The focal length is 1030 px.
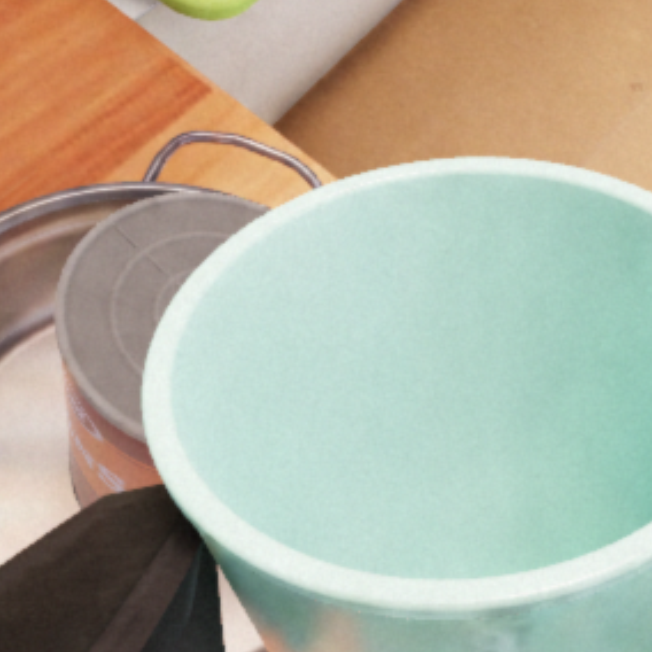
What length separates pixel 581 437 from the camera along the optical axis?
0.107m

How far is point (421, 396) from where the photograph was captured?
0.109m

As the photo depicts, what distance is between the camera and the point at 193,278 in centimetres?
8.7

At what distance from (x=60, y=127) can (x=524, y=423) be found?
170 mm

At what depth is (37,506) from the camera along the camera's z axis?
204 mm

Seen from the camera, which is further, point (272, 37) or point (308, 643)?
point (272, 37)

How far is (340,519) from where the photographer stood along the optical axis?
4.42 inches

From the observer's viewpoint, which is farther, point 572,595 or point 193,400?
point 193,400

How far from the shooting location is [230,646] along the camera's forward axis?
0.197 m

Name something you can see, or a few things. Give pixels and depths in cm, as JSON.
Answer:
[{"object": "mint green cup", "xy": [407, 354], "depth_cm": 10.6}]

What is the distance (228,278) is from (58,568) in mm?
28

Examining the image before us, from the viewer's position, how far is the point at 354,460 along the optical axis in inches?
4.33

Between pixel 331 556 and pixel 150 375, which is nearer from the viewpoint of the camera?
pixel 150 375

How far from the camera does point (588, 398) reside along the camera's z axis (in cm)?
10.3

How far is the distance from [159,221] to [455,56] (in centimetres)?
27.7

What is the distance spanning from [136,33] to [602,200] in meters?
0.200

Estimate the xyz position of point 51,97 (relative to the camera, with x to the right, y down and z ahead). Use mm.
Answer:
(-61, -51, 253)

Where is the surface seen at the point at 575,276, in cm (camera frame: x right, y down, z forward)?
(2.3, -0.5, 9.6)
